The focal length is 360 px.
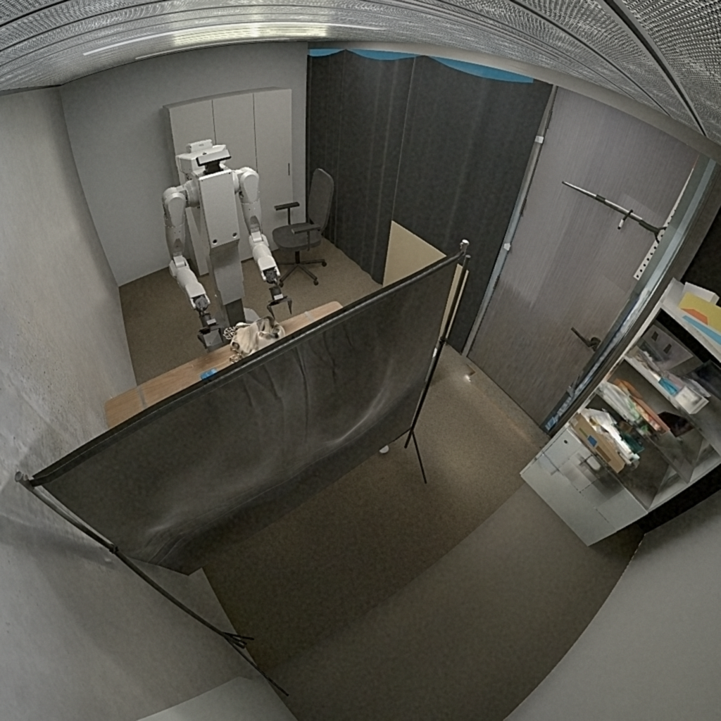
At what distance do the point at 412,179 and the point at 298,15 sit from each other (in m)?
2.06

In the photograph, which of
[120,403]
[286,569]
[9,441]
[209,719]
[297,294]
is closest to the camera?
[9,441]

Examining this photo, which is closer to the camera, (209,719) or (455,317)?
(209,719)

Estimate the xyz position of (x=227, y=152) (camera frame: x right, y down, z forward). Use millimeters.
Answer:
(-652, -1022, 1485)

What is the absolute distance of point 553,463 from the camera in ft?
6.82

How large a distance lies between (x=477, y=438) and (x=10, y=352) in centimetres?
277.5

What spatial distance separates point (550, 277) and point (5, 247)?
2851mm

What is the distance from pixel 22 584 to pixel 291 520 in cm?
183.2

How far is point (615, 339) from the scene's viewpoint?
1.81 m

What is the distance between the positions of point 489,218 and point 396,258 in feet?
3.77

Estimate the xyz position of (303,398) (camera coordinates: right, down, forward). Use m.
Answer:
(-0.162, 0.107, 1.008)

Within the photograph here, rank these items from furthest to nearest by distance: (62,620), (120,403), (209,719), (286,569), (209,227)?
1. (286,569)
2. (209,227)
3. (120,403)
4. (209,719)
5. (62,620)

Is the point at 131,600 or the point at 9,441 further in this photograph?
the point at 131,600

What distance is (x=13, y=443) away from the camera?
590 millimetres

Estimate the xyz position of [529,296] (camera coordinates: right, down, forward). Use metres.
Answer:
(1.192, -0.450, 2.331)

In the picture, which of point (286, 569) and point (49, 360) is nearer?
point (49, 360)

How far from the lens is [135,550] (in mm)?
978

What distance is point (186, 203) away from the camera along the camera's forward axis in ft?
5.38

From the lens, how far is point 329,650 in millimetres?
1575

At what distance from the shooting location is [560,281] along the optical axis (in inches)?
81.31

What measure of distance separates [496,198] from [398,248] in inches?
47.06

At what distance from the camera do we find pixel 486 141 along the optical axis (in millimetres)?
1974

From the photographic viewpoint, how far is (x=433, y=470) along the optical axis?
2409mm
